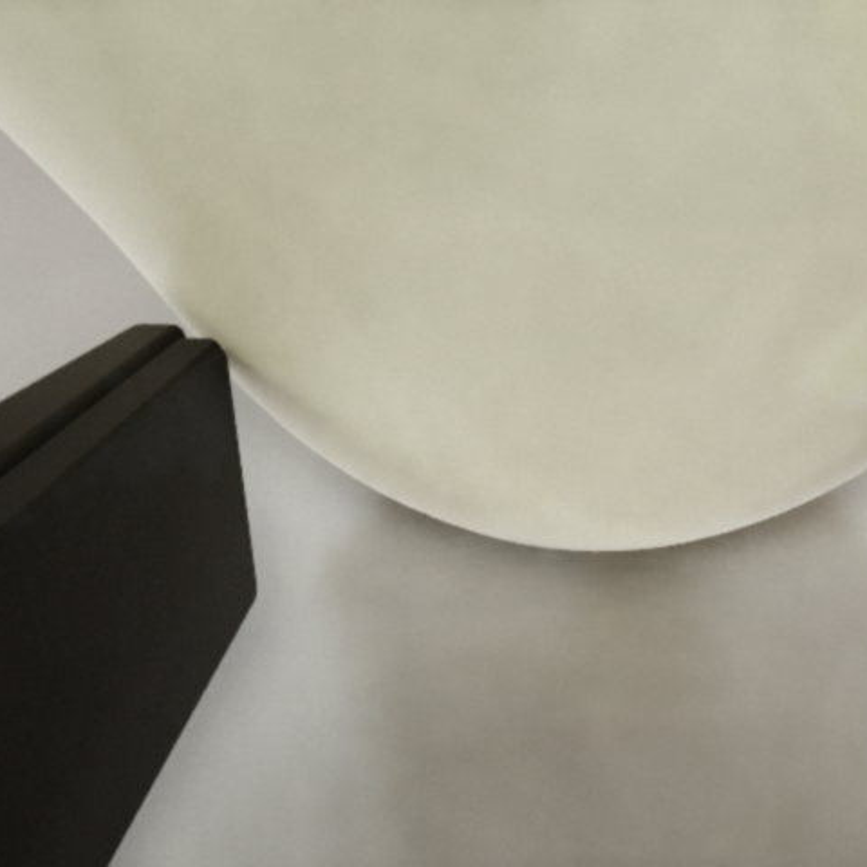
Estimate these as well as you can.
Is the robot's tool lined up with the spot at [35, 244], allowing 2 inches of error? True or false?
False.
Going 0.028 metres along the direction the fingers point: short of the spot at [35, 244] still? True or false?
True.
